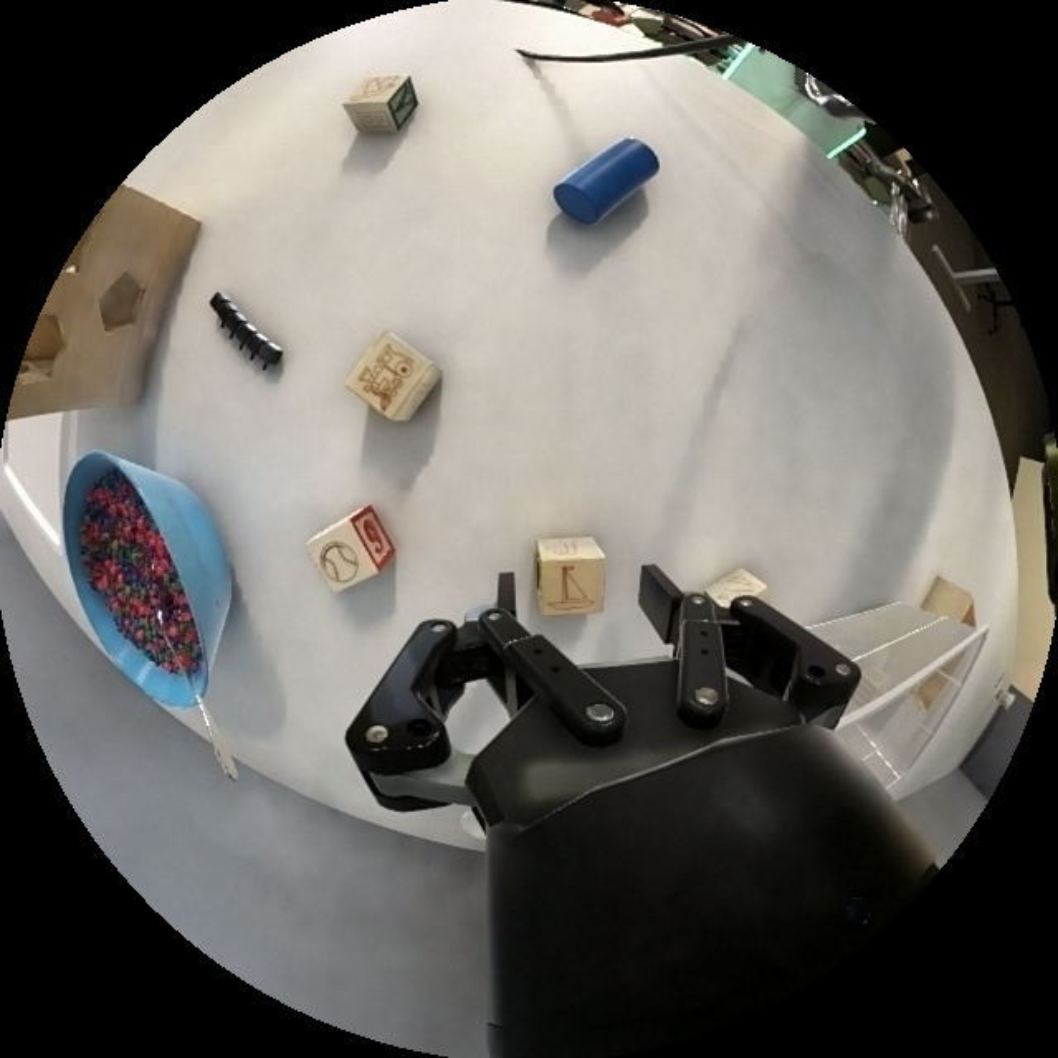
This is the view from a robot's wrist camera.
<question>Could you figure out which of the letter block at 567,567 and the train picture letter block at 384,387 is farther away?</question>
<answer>the letter block</answer>
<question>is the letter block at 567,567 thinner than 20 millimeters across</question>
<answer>no</answer>
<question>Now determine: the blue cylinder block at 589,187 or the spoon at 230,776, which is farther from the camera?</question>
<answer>the blue cylinder block</answer>
